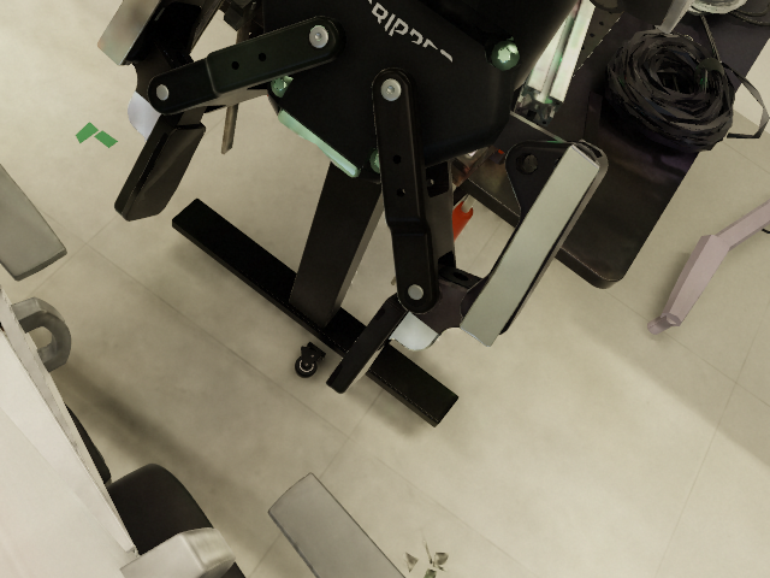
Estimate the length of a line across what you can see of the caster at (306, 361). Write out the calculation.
Actual span ~ 6.6 cm
Edge pixels: (298, 376), (316, 346)
Span in the image = sqrt((316 - 298)**2 + (376 - 346)**2) = 35 px
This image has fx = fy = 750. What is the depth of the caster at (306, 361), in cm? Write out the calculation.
Depth = focal length * actual span / span in the image = 750 * 6.6 / 35 = 141.4 cm
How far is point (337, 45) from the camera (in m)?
0.203
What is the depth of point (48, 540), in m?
0.076
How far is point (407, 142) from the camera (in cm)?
20.1
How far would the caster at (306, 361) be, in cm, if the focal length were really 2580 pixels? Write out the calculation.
Depth = focal length * actual span / span in the image = 2580 * 6.6 / 35 = 486.5 cm
